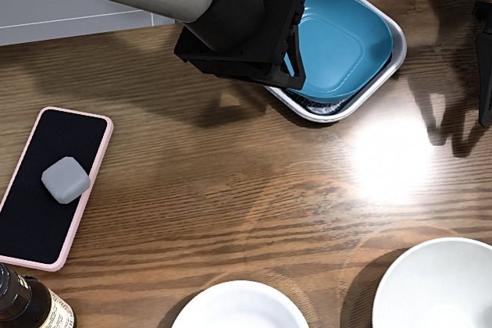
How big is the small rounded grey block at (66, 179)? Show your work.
Physical size ≈ 3.6 cm
Endpoints: (50, 192), (82, 167)
Size in pixels = sqrt((82 - 50)^2 + (192 - 167)^2) = 41 px
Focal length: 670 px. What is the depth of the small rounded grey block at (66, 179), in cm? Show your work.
Depth = focal length * physical size / size in pixels = 670 * 3.6 / 41 = 58.8 cm
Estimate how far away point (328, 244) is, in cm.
62.9
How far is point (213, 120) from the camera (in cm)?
68.7
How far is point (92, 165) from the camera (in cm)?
64.9
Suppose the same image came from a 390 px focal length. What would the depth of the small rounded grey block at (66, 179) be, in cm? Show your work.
Depth = focal length * physical size / size in pixels = 390 * 3.6 / 41 = 34.2 cm
